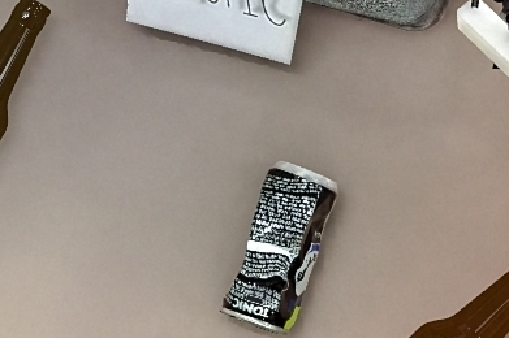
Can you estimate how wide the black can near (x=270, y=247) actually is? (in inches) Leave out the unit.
2.0
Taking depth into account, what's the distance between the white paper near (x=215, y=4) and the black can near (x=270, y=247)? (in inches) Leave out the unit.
6.9
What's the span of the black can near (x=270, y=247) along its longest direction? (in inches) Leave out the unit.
4.4
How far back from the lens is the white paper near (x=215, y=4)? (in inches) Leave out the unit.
42.5
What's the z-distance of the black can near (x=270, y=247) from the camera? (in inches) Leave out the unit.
41.4
